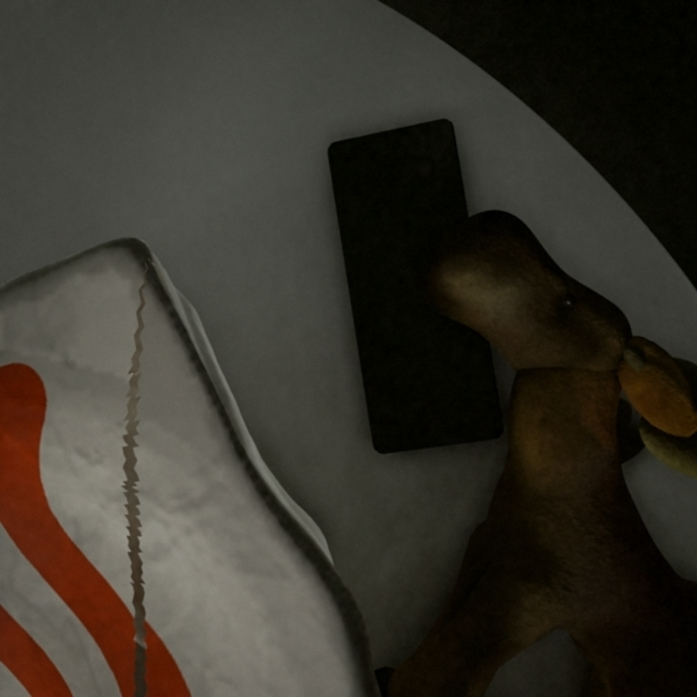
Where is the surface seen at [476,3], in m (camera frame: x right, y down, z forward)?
(0.288, -0.779, 1.319)

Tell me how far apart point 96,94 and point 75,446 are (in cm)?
19.5

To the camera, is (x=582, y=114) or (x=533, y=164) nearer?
(x=533, y=164)

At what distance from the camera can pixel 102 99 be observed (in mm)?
279

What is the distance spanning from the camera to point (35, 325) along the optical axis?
0.17m

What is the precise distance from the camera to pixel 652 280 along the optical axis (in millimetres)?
240

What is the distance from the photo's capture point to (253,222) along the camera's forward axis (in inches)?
10.49

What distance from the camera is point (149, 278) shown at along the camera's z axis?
0.531 feet

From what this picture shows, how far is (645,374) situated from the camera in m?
0.18

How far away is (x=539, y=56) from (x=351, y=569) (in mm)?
1345

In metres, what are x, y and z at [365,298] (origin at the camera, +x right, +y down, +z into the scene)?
(0.007, -0.019, 0.227)

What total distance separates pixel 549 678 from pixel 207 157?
27.1 cm

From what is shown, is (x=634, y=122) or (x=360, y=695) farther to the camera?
(x=634, y=122)

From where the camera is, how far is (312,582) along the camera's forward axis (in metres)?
0.15

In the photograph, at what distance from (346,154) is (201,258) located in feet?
0.28

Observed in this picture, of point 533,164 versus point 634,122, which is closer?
point 533,164

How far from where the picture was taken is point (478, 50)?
4.316 ft
